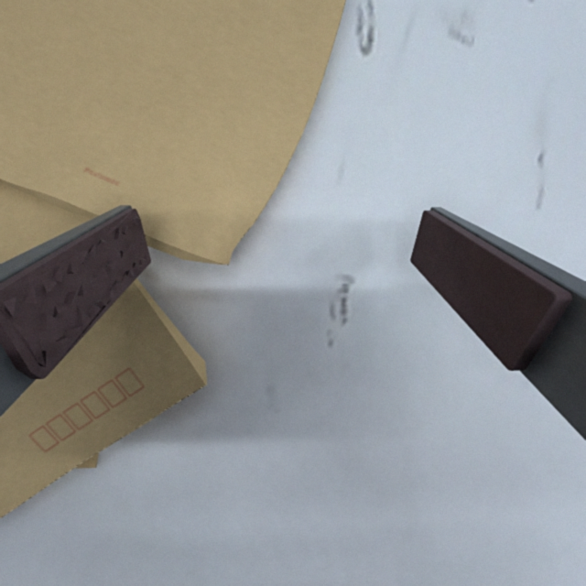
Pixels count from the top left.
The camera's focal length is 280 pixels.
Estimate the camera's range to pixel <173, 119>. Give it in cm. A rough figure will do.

around 11 centimeters

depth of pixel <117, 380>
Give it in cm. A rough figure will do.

around 12 centimeters

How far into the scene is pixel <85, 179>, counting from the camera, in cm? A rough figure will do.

around 11 centimeters

